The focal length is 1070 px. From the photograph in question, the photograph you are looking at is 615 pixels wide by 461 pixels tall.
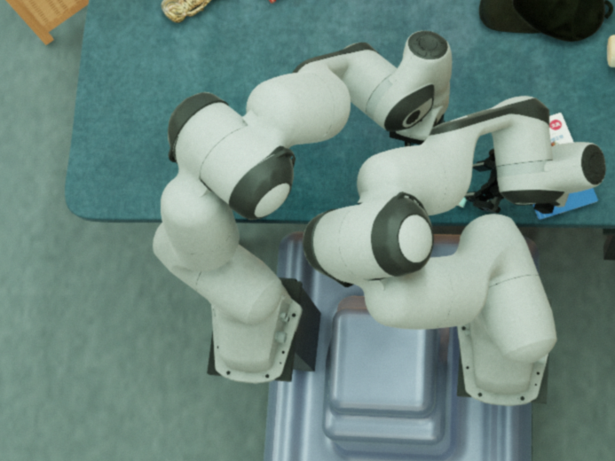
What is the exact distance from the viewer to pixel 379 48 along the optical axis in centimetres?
232.3

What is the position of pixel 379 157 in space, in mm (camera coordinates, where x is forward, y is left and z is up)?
(1592, -107, 109)

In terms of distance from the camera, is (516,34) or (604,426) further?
(604,426)

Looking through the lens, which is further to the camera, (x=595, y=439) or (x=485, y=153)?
(x=595, y=439)

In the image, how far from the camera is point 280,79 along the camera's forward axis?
1.591 meters

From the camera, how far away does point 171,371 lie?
2944mm

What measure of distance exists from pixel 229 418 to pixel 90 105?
96.2 centimetres

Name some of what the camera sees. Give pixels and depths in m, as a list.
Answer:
- black cap (538,8): 2.205 m

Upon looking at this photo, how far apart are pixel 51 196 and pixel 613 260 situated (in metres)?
1.604

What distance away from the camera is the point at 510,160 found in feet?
5.871

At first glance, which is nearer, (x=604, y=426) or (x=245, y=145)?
(x=245, y=145)

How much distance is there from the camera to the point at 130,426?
9.577 feet

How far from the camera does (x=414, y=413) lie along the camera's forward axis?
2.082 meters

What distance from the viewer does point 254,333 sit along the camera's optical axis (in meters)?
2.073

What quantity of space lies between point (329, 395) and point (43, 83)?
1622mm

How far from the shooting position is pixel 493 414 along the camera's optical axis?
7.894 feet

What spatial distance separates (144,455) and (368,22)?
1.323m

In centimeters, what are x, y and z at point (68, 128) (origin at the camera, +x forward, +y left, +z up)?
(320.5, 71.3, 30.6)
